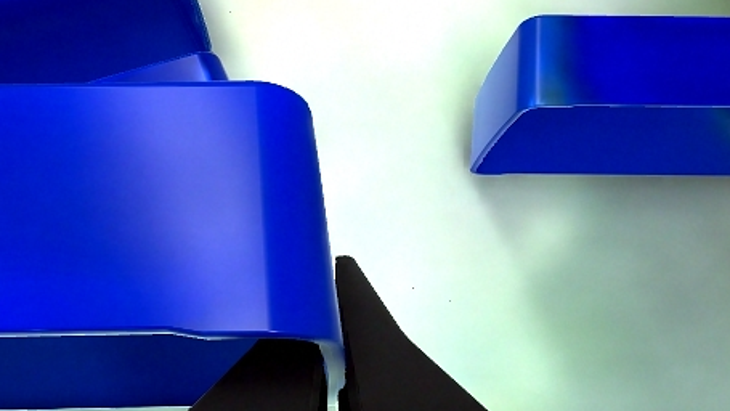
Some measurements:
distance from camera to the blue case @ (647, 114)? Give it in millimeters. Tell me briefly.
268 millimetres.
Relative to the camera, is point (5, 56) farther off than point (263, 209)? Write 1 for yes and 0 for no.
1
How much distance separates the camera from point (703, 349)? Give it in millimeters. Tell me briefly.
Close to 255 millimetres.
How far back from the lens is point (47, 209)? Give it in millimeters. Tell me briefly.
I'd estimate 66 millimetres.
How distant is point (47, 209) from the blue case @ (647, 114)? Give it in millimeters. Tell me briefly.
~256 millimetres
How far is point (340, 180) from me, looking through this camera? Give it in millimeters. Tell me briefly.
About 262 millimetres.
Report the depth value at point (5, 394). Give it in millimeters. Tell me briefly.
Looks like 127 millimetres.
